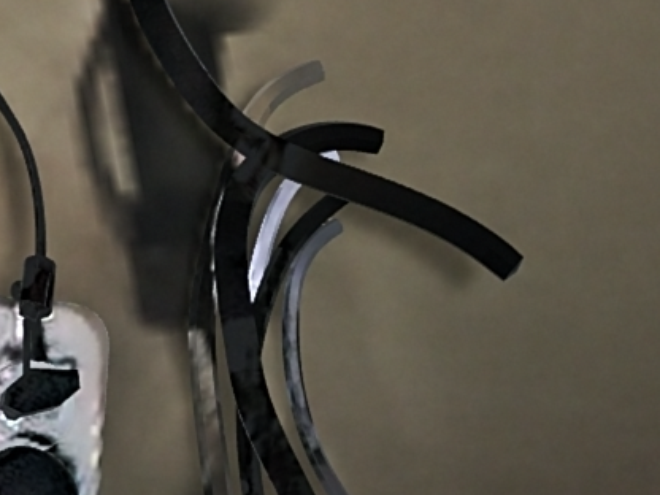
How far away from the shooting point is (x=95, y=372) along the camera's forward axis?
0.518 m

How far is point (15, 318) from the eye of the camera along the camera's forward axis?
0.518 meters

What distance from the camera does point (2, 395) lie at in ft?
1.574

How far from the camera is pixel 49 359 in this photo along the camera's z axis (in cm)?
51.5

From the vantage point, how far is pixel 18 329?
1.695ft

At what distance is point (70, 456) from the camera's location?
1.648 ft

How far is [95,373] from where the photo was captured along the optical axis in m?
0.518
